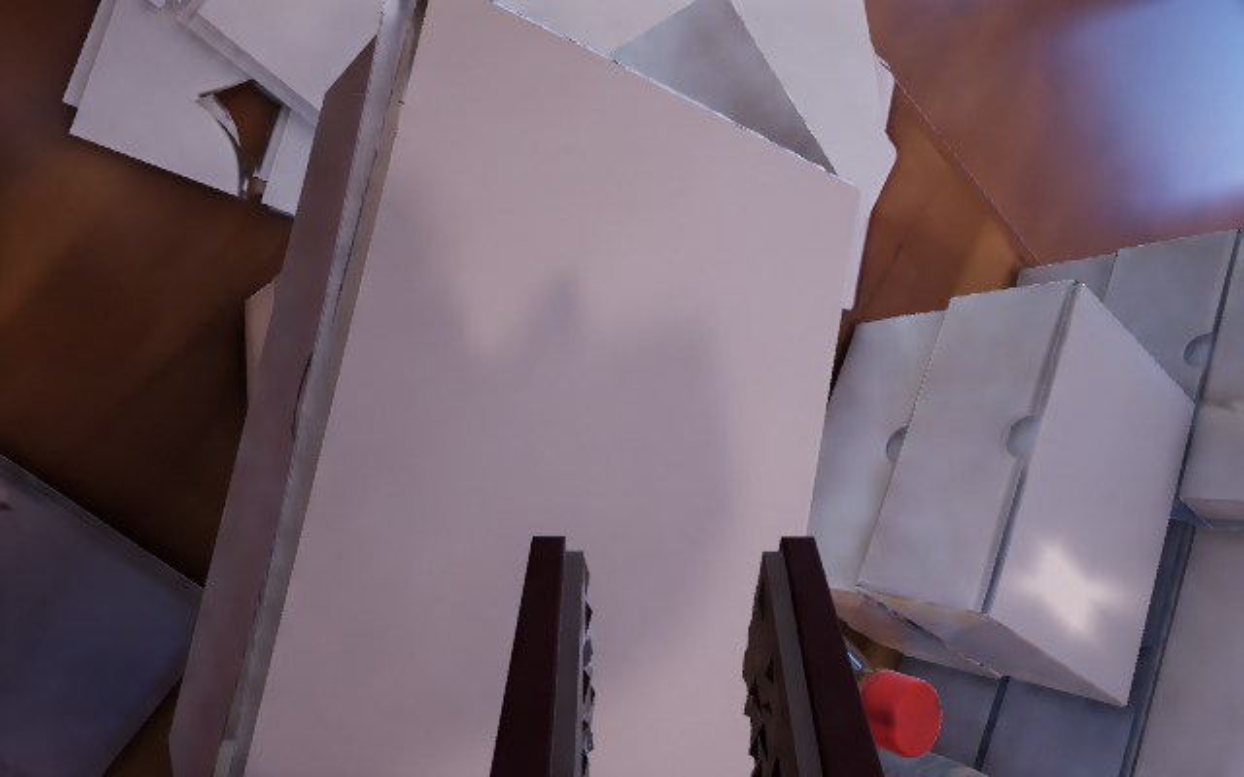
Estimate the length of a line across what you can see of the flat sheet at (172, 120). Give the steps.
Physical size ≈ 5.4 cm
Edges: (156, 166), (203, 39)
Apparent size = √((203 − 156)² + (166 − 39)²) = 135 px
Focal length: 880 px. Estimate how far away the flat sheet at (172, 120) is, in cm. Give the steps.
Distance = focal length × physical size / apparent size = 880 × 5.4 / 135 = 35.2 cm
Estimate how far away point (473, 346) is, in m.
0.167
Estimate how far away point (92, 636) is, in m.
0.305
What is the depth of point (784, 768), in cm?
8.0
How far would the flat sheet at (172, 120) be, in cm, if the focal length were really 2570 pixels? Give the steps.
Distance = focal length × physical size / apparent size = 2570 × 5.4 / 135 = 102.8 cm
